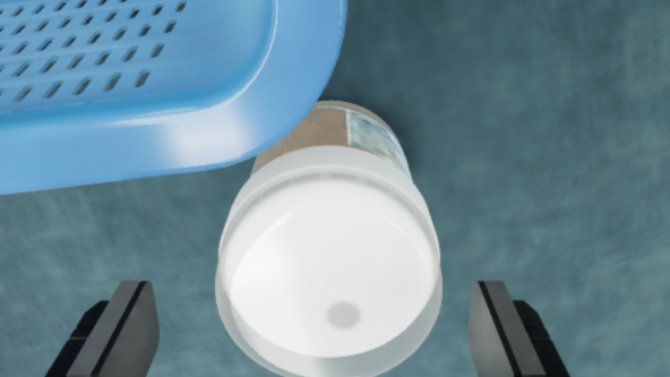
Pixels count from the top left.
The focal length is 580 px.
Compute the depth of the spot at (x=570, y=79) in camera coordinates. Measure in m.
roughly 0.234 meters
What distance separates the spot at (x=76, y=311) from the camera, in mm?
roughly 282 millimeters
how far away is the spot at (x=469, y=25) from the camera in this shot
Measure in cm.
roughly 22.5 centimeters
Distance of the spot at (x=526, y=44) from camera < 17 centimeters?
no
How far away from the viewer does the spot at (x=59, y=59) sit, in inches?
roughly 6.4 inches
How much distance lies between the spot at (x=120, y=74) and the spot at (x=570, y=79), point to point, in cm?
roughly 17.3 centimeters
